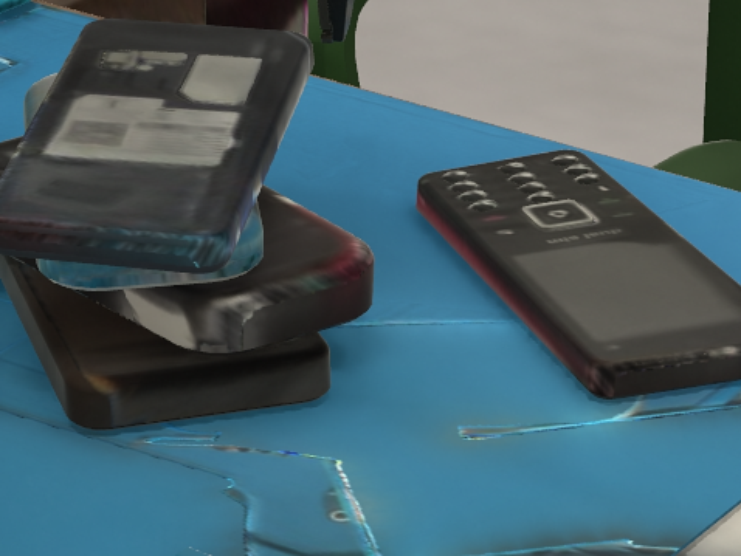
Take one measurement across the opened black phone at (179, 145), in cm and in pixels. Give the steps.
True size ≈ 6.2 cm
Endpoints: (24, 131), (274, 155)
Size in pixels = √((274 - 24)² + (155 - 131)²) = 251 px
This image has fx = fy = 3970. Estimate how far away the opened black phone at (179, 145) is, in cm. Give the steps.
Depth = focal length × true size / size in pixels = 3970 × 6.2 / 251 = 98.1 cm
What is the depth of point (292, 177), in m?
1.095
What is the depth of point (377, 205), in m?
1.079
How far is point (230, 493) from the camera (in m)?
0.928
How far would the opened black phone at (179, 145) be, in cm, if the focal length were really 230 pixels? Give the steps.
Depth = focal length × true size / size in pixels = 230 × 6.2 / 251 = 5.7 cm
